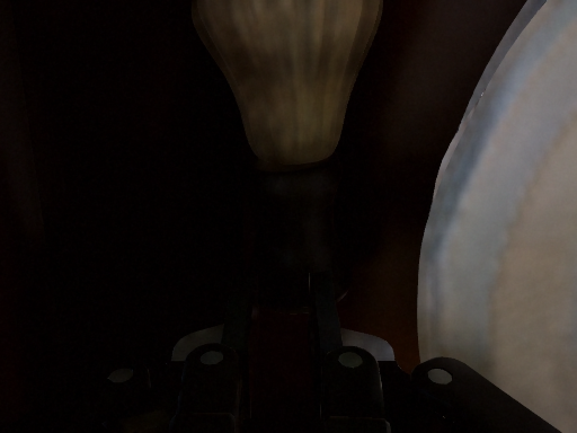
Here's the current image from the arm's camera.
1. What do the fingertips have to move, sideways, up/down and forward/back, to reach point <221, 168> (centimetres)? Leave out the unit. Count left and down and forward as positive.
(2.2, -2.4, 4.7)
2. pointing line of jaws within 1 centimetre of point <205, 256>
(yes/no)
no
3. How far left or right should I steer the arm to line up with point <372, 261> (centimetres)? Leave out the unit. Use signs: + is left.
-3.1
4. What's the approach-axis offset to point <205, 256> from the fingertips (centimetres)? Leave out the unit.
3.4
